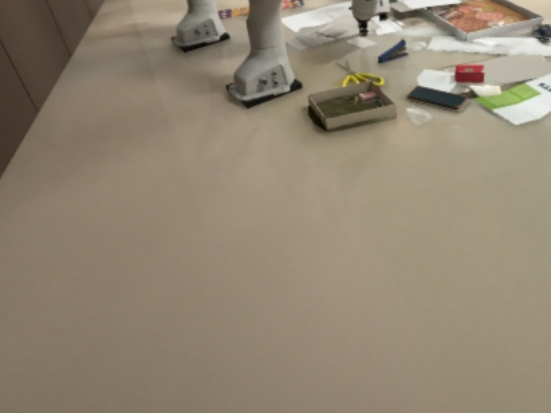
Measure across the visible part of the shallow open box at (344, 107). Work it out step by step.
Real span ~ 24.2 cm
Opposite edges: (308, 115), (389, 98)
Span in pixels = sqrt((389 - 308)**2 + (115 - 98)**2) = 83 px
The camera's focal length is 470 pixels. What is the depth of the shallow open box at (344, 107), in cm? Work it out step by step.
Distance from the camera = focal length * real span / span in pixels = 470 * 24.2 / 83 = 137.0 cm
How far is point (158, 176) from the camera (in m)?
1.237
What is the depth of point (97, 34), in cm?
223.1
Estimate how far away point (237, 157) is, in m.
1.270
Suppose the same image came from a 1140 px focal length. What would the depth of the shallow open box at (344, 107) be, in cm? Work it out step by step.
Distance from the camera = focal length * real span / span in pixels = 1140 * 24.2 / 83 = 332.4 cm
